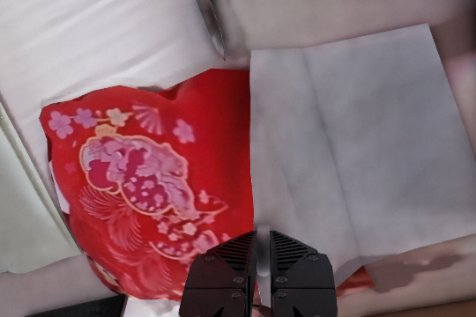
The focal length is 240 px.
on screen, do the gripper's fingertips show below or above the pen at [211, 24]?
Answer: Below
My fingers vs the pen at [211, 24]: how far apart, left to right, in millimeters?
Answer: Left 43 mm
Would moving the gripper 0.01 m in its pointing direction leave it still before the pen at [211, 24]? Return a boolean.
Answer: True
